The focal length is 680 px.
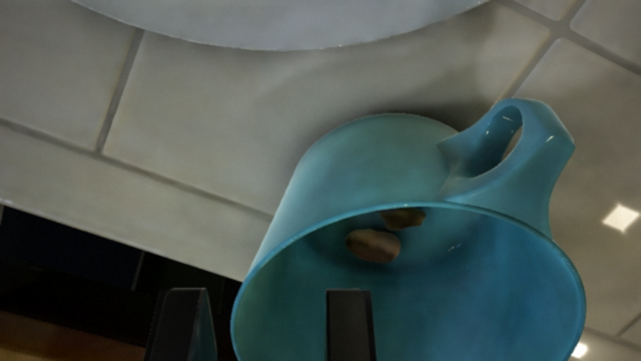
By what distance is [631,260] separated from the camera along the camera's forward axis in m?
0.262

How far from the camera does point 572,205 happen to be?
24.4cm

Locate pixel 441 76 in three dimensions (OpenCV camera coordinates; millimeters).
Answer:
(37, -32, 212)

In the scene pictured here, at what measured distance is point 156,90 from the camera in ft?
0.702

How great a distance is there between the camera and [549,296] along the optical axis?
0.661 feet

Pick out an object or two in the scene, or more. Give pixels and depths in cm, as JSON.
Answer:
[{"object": "brown irregular chunk", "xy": [406, 216], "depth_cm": 23.1}]

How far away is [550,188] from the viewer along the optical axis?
0.159 m

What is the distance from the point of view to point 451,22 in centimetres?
20.0

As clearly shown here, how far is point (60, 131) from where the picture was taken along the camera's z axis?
22.4 cm

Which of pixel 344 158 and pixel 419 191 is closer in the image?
pixel 419 191

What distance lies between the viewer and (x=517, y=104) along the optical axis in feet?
0.546

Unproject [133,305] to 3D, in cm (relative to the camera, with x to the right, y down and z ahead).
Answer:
(-15.4, 10.2, 56.2)

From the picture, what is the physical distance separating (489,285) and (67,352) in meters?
0.373

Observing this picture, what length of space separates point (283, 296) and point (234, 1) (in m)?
0.098

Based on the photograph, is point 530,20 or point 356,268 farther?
point 356,268

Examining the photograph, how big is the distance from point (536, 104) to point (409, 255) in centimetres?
10.2

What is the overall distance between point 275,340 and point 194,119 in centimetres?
7.5

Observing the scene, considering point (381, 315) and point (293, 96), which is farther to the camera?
point (381, 315)
